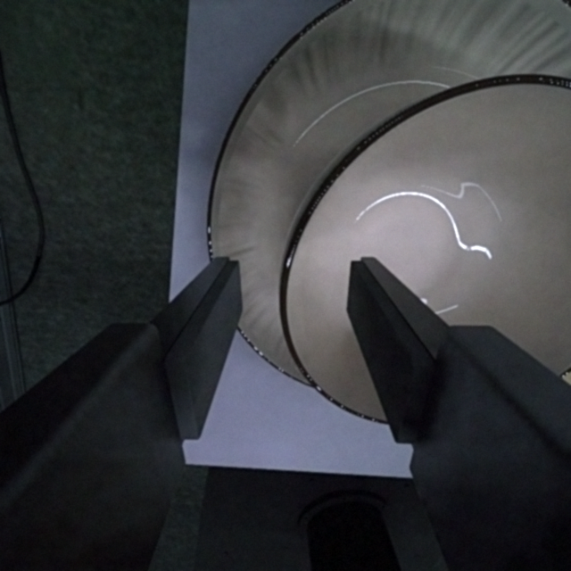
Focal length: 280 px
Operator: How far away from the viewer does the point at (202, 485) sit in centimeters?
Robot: around 114.4 cm
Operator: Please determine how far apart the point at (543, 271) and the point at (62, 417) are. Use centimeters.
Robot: around 15.7 cm
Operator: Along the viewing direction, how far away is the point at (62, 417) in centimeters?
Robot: around 2.5 cm
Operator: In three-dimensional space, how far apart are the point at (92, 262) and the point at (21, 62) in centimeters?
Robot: around 43.5 cm
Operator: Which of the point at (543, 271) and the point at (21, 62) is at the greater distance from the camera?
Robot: the point at (21, 62)
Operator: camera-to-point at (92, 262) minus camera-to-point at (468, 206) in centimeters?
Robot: around 63.0 cm
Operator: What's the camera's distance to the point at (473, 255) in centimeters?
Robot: around 13.5 cm
